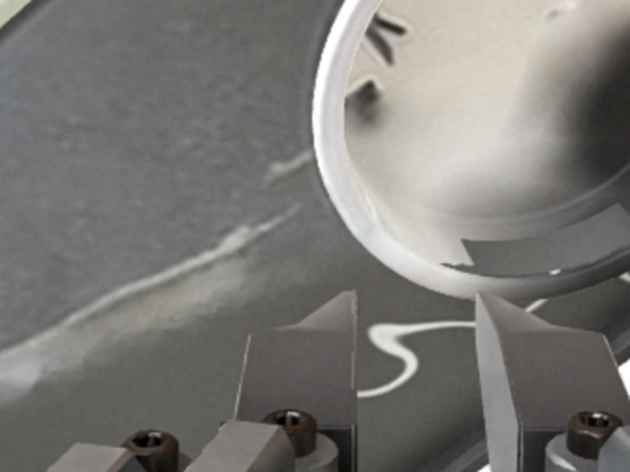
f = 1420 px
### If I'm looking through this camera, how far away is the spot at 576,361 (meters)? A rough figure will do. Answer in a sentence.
The spot at 576,361 is at a depth of 0.16 meters.

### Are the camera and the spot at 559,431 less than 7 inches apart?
Yes.

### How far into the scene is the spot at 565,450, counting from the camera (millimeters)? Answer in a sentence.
The spot at 565,450 has a depth from the camera of 134 millimeters.

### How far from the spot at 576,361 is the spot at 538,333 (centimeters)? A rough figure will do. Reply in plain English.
Straight-line distance, the spot at 538,333 to the spot at 576,361: 1 centimeter.

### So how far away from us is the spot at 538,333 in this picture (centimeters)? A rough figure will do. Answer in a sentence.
The spot at 538,333 sits 17 centimeters from the camera.

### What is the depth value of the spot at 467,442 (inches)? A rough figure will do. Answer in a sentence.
The spot at 467,442 has a depth from the camera of 11 inches.

